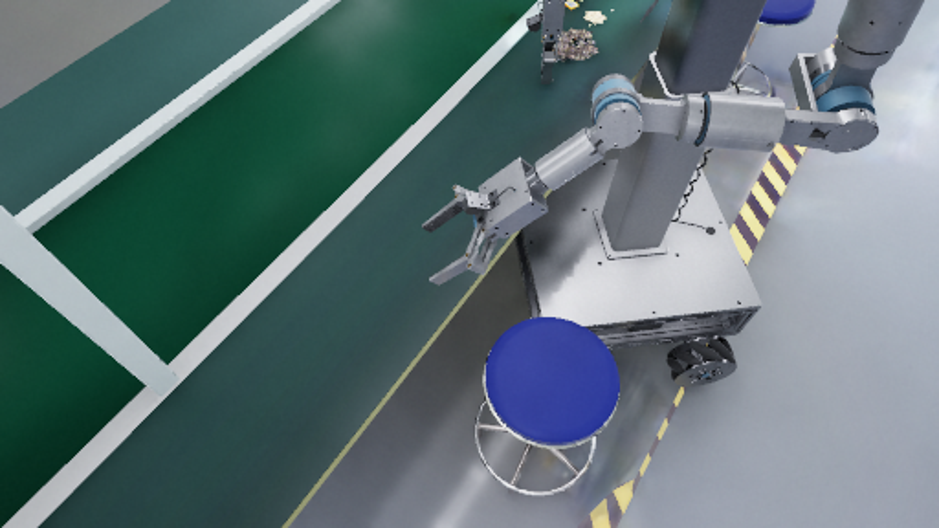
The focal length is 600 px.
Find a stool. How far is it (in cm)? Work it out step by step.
Position in the image: (571, 400)
Opposite edges: (486, 397), (610, 418)
Size in pixels = √((610 - 486)² + (418 - 397)²) = 126 px
Physical size ≈ 26.3 cm
Depth = focal length · physical size / size in pixels = 600 · 26.3 / 126 = 125.2 cm
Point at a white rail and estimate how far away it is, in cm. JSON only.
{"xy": [215, 329], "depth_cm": 105.4}
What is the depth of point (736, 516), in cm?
160.8
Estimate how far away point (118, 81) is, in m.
1.402
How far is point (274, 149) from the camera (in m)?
1.313
